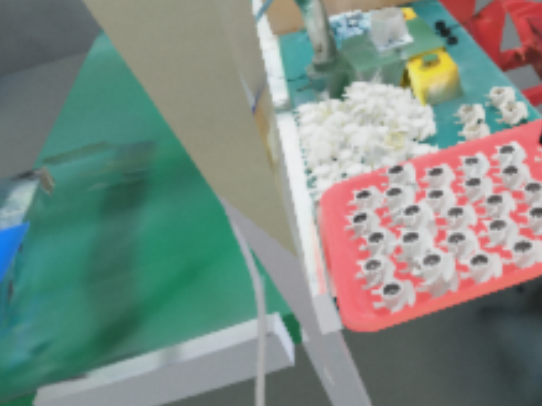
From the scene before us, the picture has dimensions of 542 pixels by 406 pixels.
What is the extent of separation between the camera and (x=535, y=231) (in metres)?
0.678

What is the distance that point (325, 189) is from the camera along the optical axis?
87.0 cm

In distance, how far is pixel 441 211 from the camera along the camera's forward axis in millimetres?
761

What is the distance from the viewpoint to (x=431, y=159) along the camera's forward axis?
0.834 meters

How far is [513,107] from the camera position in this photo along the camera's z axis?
2.907 ft

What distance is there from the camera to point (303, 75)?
1236mm

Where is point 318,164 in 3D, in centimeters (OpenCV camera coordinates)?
(7.5, -5.3, 92.6)

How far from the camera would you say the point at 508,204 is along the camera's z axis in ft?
2.331

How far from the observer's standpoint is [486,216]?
718 mm

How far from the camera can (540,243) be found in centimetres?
64.1
